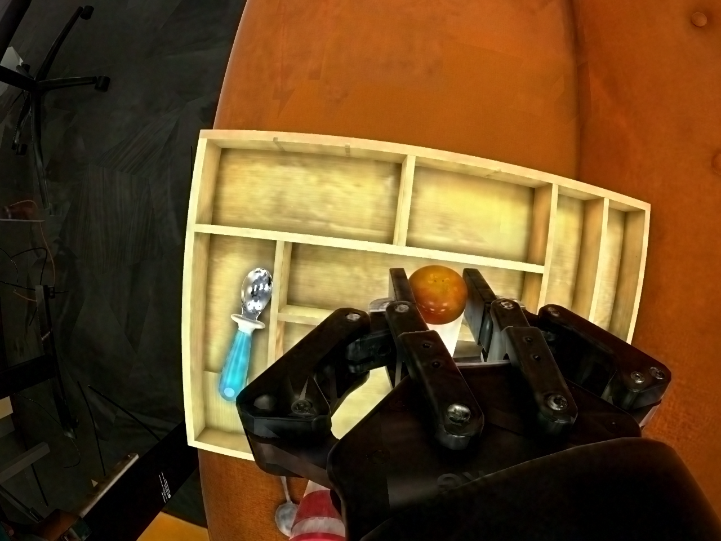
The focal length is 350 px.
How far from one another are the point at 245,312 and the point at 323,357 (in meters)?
0.225

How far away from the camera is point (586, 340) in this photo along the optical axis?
101 mm

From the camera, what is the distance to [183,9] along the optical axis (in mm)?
839

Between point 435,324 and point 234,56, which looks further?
point 234,56

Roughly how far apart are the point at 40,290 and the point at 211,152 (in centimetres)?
120.2

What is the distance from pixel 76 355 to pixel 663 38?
5.541 feet

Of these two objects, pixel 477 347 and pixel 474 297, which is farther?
pixel 477 347

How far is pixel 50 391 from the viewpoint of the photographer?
3.207ft

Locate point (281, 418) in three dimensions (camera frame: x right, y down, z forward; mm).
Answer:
(-19, 35, 76)

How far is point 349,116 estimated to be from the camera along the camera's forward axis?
416 mm

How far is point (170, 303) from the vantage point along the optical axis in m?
0.908

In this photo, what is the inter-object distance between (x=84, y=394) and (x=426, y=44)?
4.844ft

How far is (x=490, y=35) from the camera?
0.405m

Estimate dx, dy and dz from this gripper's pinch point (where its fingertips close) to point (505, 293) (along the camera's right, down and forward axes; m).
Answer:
(0.103, 0.014, 0.143)

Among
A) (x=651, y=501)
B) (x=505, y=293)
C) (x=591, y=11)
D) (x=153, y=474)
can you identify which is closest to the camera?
(x=651, y=501)

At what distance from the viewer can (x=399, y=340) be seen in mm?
103

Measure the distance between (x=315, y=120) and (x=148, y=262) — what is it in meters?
0.768

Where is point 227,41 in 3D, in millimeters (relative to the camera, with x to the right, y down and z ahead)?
(-404, -694, 842)

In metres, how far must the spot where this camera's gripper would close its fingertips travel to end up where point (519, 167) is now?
0.170

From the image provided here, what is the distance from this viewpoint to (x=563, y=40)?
41.0cm

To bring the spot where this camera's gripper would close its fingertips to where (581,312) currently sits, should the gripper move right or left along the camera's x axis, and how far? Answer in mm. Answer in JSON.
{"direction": "right", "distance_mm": 183}

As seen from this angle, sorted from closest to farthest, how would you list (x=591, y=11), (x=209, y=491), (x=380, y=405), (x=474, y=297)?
1. (x=380, y=405)
2. (x=474, y=297)
3. (x=591, y=11)
4. (x=209, y=491)

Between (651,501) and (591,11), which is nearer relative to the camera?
(651,501)

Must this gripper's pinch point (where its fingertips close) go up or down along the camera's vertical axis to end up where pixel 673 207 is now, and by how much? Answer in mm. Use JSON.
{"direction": "up", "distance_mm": 77}

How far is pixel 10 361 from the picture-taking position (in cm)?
99.0

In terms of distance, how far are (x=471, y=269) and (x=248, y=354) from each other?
0.225 m

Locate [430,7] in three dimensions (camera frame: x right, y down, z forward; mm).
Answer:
(103, -385, 402)
